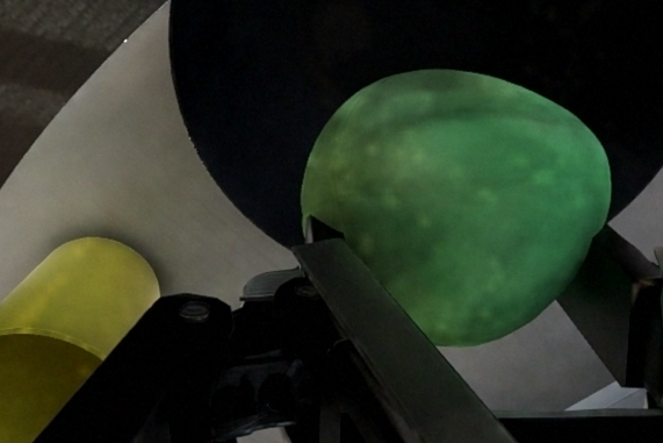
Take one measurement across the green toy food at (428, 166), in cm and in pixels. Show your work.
Actual size ≈ 5.8 cm
Edge pixels: (348, 100), (568, 283)
Size in the image = sqrt((568 - 348)^2 + (283 - 100)^2) = 286 px
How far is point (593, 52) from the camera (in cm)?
27.7
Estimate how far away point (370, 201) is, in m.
0.139
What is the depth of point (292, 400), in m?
0.118
